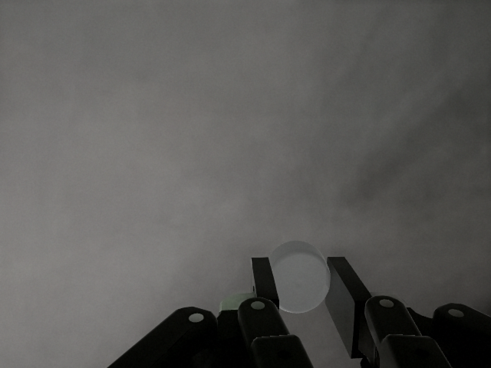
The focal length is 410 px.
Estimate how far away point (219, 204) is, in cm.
19.4
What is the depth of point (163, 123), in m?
0.183
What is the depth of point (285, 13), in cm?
17.2
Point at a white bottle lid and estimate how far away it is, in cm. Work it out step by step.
Position in the image: (289, 261)
Edge pixels: (294, 240), (309, 310)
Span in the image = √((309 - 294)² + (310 - 240)²) = 72 px
True span ≈ 2.9 cm
Distance = focal length · true span / span in the image = 410 · 2.9 / 72 = 16.5 cm
